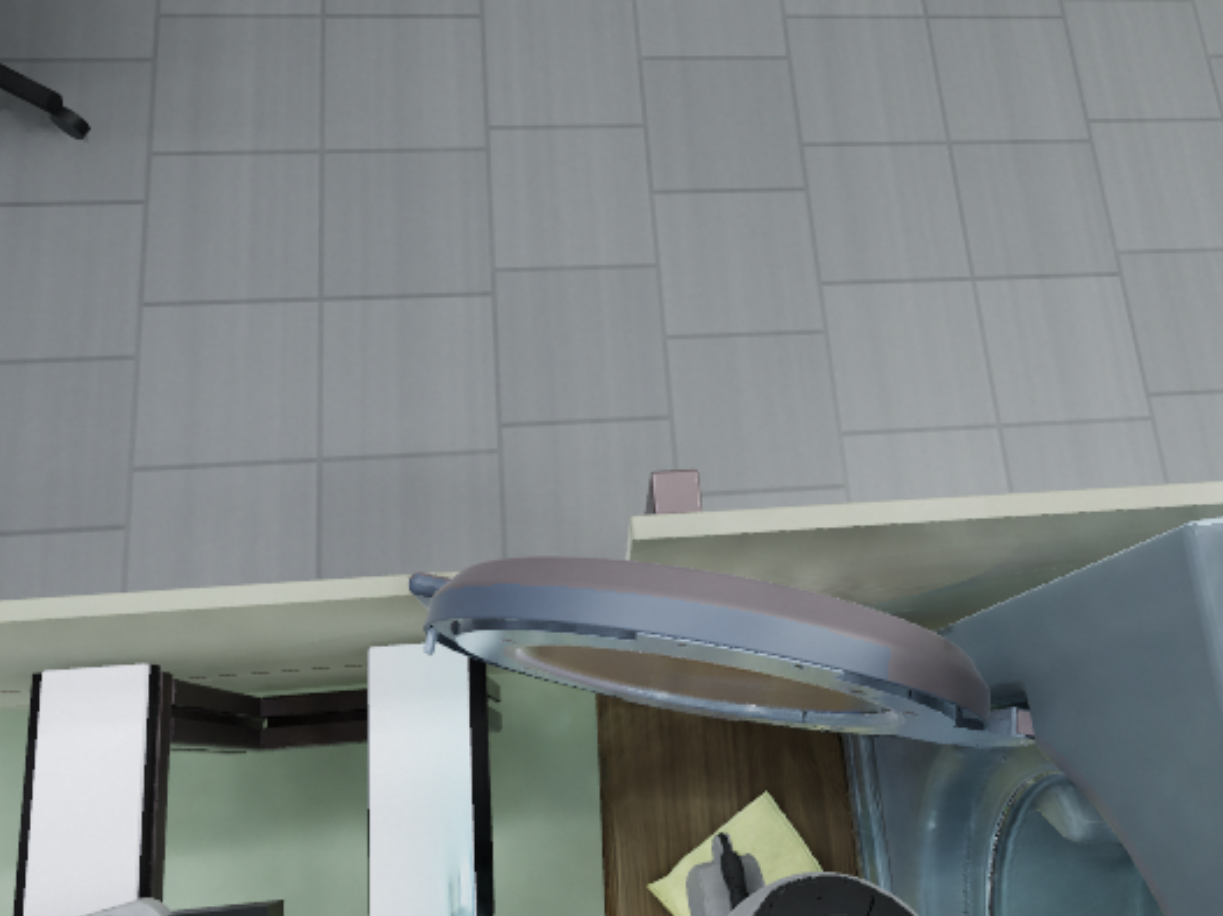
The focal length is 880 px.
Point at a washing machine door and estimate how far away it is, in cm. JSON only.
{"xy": [803, 663], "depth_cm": 28.5}
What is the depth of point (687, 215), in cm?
169.1
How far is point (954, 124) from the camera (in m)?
1.80
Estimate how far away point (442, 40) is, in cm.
173.3
